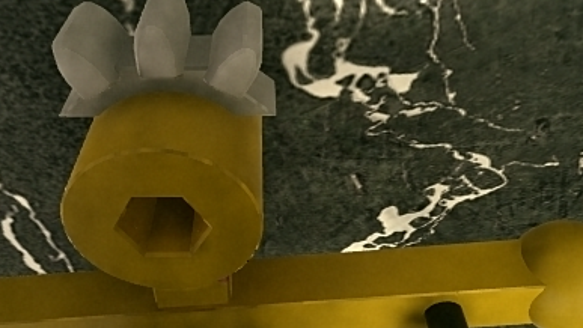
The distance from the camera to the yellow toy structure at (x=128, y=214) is 6.1 cm.
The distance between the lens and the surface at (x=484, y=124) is 13.6 cm.
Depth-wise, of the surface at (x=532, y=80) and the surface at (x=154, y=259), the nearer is the surface at (x=154, y=259).
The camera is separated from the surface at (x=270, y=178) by 14.6 cm.
